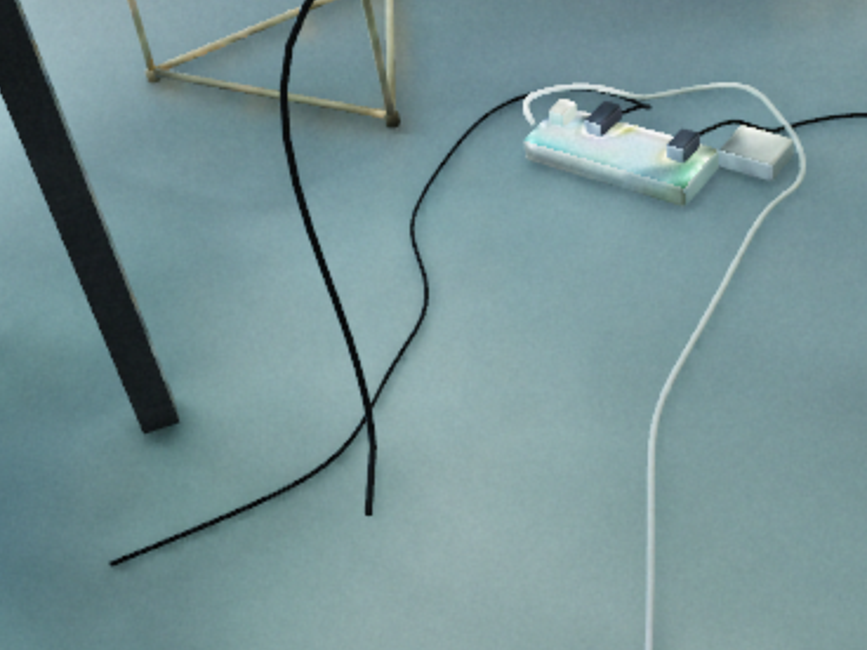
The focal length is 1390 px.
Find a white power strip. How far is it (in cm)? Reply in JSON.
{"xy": [561, 144], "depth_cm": 181.1}
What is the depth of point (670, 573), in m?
1.32
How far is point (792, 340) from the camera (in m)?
1.53
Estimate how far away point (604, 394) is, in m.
1.51
